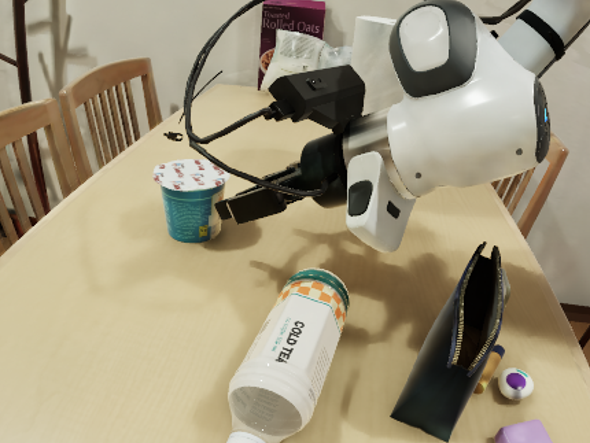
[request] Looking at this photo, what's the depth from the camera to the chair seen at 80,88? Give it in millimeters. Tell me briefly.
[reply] The camera is 911 mm from the chair seen at 80,88.
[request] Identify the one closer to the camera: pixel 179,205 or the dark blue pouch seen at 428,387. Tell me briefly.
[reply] Closer: the dark blue pouch seen at 428,387
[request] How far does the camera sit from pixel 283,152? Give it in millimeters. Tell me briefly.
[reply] 844 mm, roughly.
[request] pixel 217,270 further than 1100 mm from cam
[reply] no
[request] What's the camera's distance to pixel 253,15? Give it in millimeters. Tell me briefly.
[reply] About 1249 mm.
